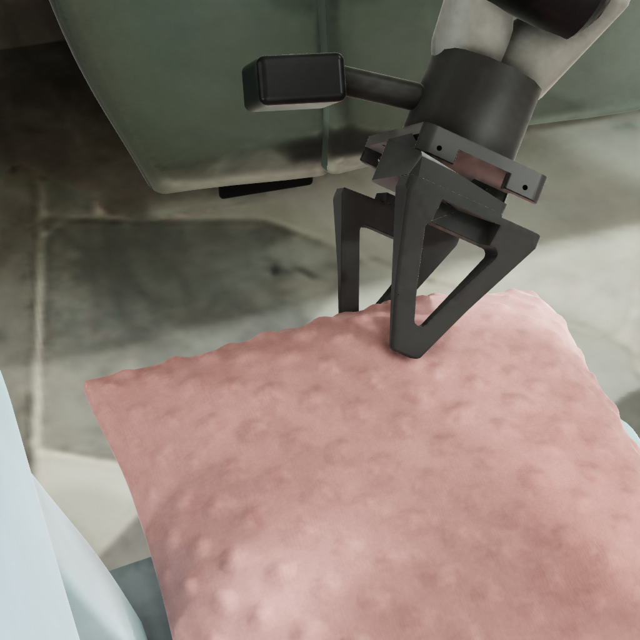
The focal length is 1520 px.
[request] What distance is pixel (282, 142) from the camera at?
[reply] 119.9 cm.
[request] Depth estimate for pixel (370, 457), please.
[reply] 65.5 cm.
[request] Distance from camera: which is greater, pixel (309, 100) or pixel (194, 227)?
[reply] Pixel (194, 227).
